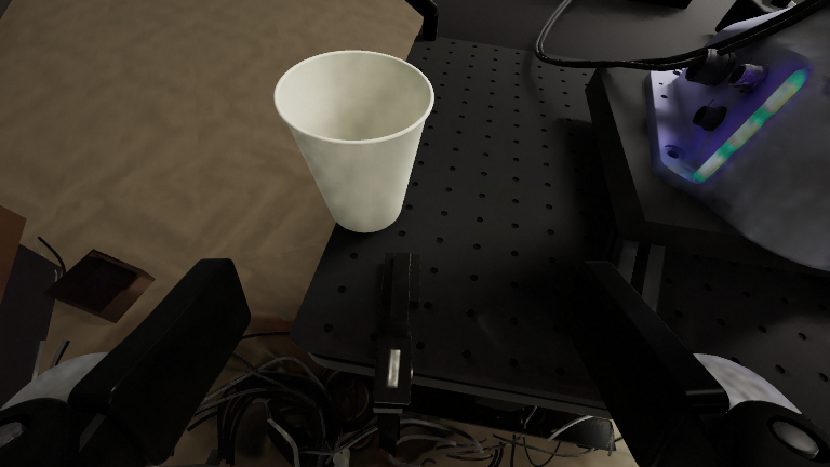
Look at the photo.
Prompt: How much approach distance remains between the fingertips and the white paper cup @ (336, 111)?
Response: approx. 17 centimetres

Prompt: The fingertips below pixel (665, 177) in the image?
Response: yes

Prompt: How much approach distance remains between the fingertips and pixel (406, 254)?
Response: approx. 10 centimetres

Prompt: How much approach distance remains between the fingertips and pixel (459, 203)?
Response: approx. 18 centimetres

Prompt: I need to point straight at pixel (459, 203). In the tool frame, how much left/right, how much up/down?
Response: right by 4 centimetres / down by 7 centimetres

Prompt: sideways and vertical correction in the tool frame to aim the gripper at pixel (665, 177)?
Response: right by 19 centimetres / down by 3 centimetres

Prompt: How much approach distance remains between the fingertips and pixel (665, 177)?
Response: approx. 15 centimetres

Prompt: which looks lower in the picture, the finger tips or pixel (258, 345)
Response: pixel (258, 345)

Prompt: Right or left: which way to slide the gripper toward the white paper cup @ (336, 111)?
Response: left

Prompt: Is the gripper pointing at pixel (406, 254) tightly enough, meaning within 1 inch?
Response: no

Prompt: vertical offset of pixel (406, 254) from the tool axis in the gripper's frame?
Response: down by 7 centimetres

